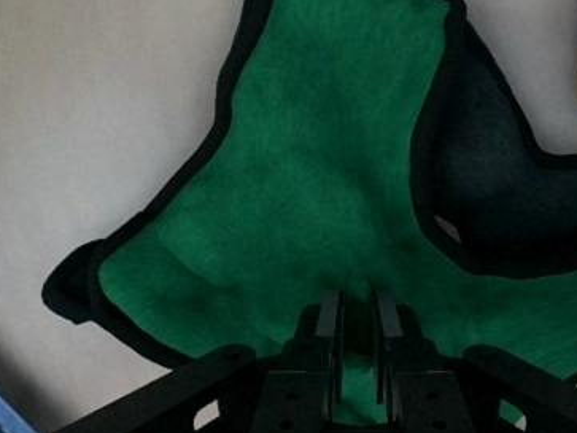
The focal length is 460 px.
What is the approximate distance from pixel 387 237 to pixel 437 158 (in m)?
0.033

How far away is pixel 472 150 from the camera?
147mm

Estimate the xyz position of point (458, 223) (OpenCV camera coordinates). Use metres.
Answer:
(0.065, 0.002, 0.168)

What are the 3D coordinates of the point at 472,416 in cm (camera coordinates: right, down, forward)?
(4.4, 4.9, 9.8)

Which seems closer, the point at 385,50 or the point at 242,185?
the point at 385,50

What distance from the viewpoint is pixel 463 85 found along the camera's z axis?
15.2 centimetres

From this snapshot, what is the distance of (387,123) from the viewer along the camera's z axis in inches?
5.69

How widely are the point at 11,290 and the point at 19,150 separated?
0.073 m

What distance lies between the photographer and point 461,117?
0.152 meters

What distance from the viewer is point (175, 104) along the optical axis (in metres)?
0.179

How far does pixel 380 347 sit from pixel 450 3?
108 millimetres

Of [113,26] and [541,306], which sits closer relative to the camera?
[541,306]

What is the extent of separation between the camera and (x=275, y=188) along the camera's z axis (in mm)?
154

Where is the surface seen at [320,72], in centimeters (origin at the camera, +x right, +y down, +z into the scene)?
(0.9, -4.7, 14.6)

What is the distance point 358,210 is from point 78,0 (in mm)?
154

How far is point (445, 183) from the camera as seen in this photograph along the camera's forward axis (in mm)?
158

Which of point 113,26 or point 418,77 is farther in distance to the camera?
point 113,26

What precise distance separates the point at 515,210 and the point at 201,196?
0.115 metres

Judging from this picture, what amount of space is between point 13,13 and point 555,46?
0.780ft

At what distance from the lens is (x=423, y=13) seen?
13.0 cm

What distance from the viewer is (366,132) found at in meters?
0.149
